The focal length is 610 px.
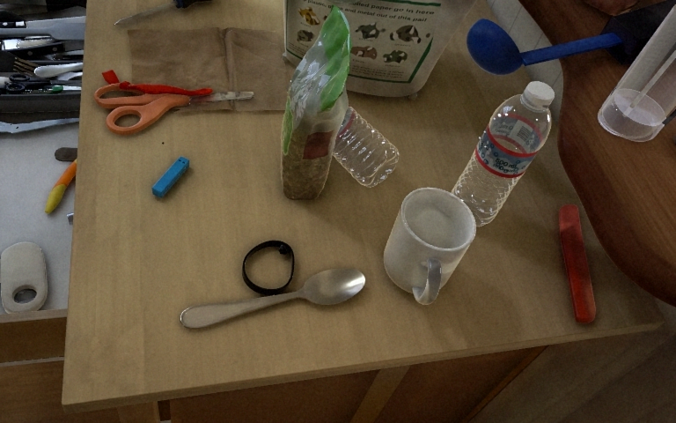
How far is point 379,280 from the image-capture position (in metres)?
0.67

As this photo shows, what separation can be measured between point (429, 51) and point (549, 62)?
0.22 m

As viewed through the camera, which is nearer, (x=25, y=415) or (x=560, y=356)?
(x=560, y=356)

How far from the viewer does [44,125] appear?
945mm

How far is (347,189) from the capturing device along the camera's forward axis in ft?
2.45

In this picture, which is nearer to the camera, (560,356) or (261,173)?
(261,173)

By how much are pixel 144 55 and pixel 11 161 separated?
0.28 meters

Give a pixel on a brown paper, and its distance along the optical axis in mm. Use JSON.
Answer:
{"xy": [224, 68], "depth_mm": 832}

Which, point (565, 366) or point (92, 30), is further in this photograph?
point (565, 366)

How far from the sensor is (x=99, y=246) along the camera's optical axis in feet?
2.07

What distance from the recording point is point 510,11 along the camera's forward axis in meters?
1.02

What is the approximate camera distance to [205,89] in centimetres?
78.4

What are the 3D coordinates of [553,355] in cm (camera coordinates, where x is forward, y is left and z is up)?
(94.3, -33.4, -22.3)

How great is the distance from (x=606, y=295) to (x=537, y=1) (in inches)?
15.83

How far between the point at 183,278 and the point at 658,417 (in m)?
0.61

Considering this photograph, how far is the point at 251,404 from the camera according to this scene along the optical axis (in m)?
0.85

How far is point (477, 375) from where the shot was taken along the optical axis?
3.385ft

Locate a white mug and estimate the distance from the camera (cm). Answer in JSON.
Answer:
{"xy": [429, 241], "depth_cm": 69.3}

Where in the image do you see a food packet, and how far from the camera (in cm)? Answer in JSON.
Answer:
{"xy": [303, 142], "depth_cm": 64.0}

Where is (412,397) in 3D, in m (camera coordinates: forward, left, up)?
(1.057, -0.129, -0.323)
